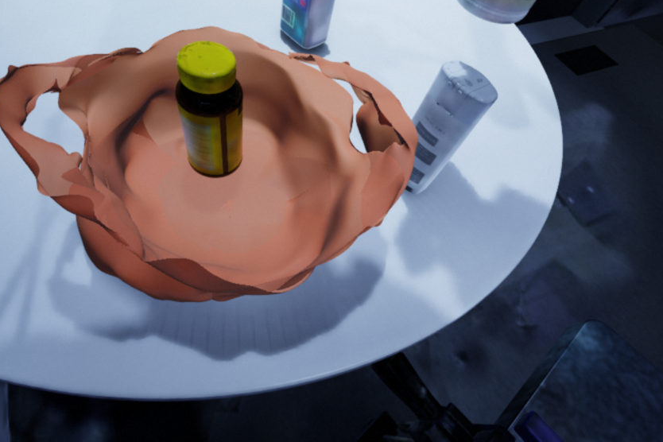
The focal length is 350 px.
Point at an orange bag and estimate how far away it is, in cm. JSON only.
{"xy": [308, 183], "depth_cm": 30.8}
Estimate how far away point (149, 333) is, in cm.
24.4
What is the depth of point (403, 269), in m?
0.299
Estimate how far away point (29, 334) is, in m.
0.233
